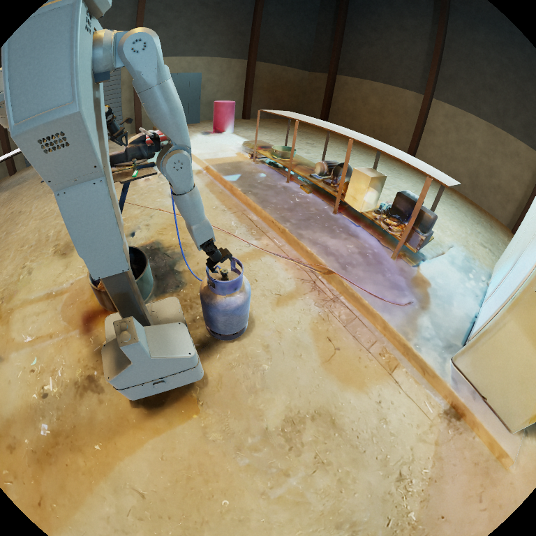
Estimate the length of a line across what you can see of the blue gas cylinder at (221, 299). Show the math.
Real size: about 28.7 cm
Endpoints: (201, 303), (250, 295)
Apparent size = sqrt((250 - 201)^2 + (303 - 295)^2) = 50 px
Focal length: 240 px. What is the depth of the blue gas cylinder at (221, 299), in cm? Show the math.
Depth = focal length * real size / apparent size = 240 * 28.7 / 50 = 137.8 cm
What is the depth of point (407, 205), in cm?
207.9
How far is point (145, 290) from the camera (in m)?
1.603
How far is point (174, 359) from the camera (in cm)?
95.6
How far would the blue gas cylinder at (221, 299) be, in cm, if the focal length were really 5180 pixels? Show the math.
Depth = focal length * real size / apparent size = 5180 * 28.7 / 50 = 2973.3 cm
